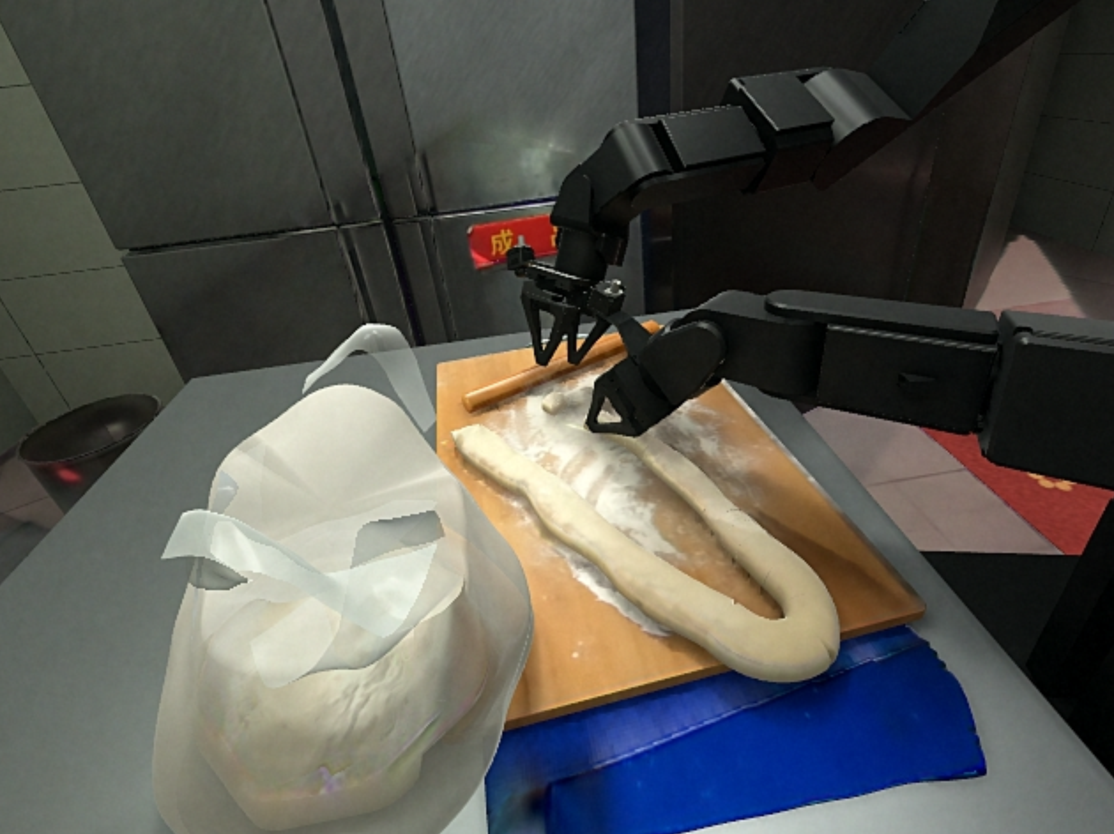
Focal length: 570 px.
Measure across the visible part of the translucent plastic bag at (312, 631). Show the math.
True span ≈ 19.6 cm
Opposite edges: (175, 625), (531, 641)
Span in pixels = √((531 − 175)² + (641 − 625)²) = 356 px
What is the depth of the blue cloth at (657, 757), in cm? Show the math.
True span ≈ 29.7 cm
Opposite edges: (484, 792), (965, 695)
Span in pixels = √((965 − 484)² + (792 − 695)²) = 491 px
Distance from the camera = focal length × true span ÷ span in pixels = 570 × 29.7 ÷ 491 = 34.5 cm
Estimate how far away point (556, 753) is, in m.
0.344
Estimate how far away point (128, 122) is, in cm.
115.5
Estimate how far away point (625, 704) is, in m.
0.367
